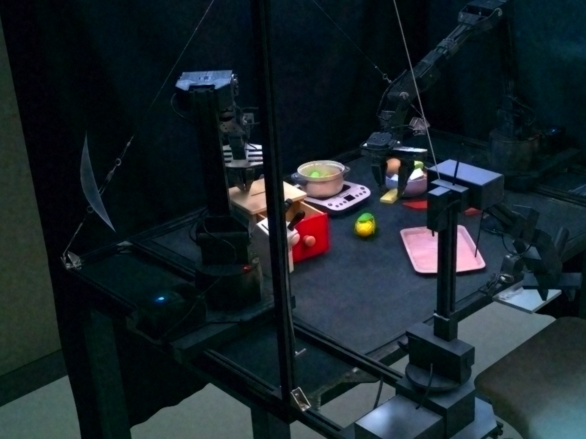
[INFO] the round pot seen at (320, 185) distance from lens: 2.15 metres
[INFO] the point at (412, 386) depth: 1.35 metres
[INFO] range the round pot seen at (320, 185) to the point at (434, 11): 0.71 metres
